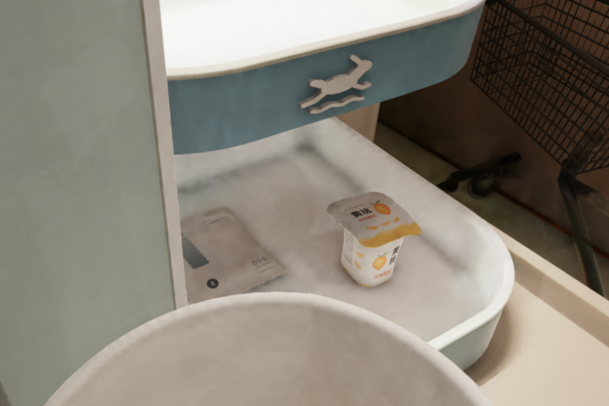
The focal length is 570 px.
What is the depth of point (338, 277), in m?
0.531
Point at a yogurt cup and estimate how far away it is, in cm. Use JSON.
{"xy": [379, 231], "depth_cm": 48.5}
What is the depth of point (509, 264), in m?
0.469
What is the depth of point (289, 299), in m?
0.095
